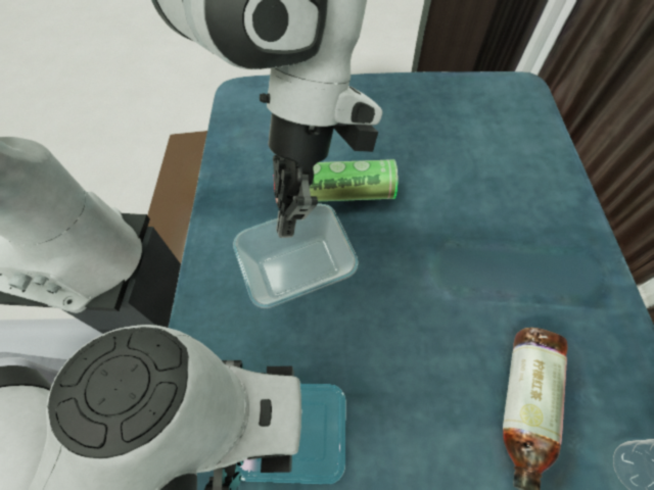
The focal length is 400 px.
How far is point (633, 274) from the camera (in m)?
1.022
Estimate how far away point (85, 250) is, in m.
0.545
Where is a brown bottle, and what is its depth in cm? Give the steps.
Location: (532, 400)
Edges: (529, 469), (541, 328)
Span in the image = sqrt((541 - 529)^2 + (469 - 328)^2) = 142 px
True span: about 17.0 cm
Distance = focal length * true span / span in the image = 400 * 17.0 / 142 = 47.9 cm
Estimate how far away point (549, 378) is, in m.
0.494
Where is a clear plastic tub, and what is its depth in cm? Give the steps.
Location: (273, 274)
Edges: (242, 274), (346, 235)
Span in the image = sqrt((346 - 242)^2 + (274 - 235)^2) = 111 px
True span: about 14.6 cm
Distance = focal length * true span / span in the image = 400 * 14.6 / 111 = 52.6 cm
